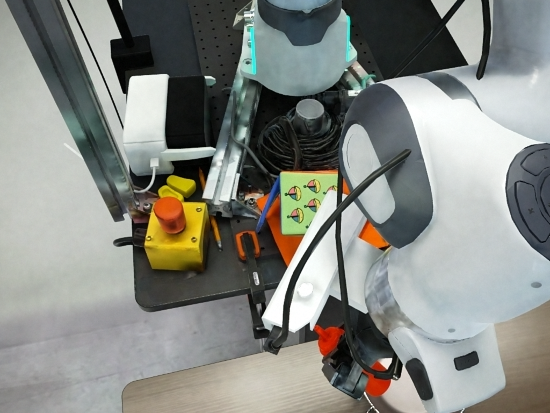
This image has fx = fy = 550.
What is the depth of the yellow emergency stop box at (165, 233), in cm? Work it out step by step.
Actual span ≈ 10.0 cm
Edges: (136, 229), (208, 239)
Span in the image = √((208 − 136)² + (239 − 229)²) = 73 px
Distance = focal length × actual span / span in the image = 550 × 10.0 / 73 = 75.3 cm
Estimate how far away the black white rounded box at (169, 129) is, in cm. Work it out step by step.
Actual span ≈ 15.5 cm
Edges: (169, 75), (169, 173)
Span in the image = 173 − 75 = 98 px
Distance = focal length × actual span / span in the image = 550 × 15.5 / 98 = 87.0 cm
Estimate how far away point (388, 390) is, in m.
0.69
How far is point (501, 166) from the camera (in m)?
0.30
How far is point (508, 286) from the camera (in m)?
0.31
